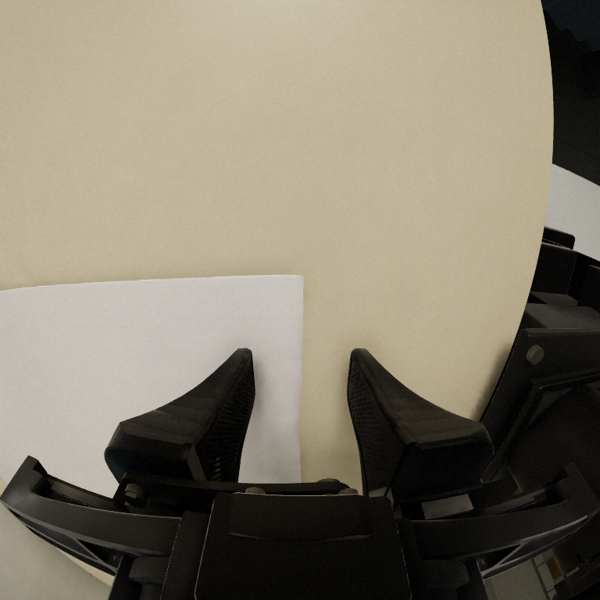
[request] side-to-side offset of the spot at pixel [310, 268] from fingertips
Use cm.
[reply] 0.3 right
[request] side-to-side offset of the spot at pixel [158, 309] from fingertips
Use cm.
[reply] 6.4 left
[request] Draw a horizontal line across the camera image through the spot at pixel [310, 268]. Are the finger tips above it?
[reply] no
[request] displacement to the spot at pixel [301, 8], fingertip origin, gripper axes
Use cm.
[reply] 0.0 left, 14.9 up, 1.2 forward
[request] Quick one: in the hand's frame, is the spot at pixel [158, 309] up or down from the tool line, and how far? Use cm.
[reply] 2.2 up
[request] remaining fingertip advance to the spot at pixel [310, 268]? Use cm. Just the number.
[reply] 1.2
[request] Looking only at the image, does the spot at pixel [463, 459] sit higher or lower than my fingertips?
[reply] lower
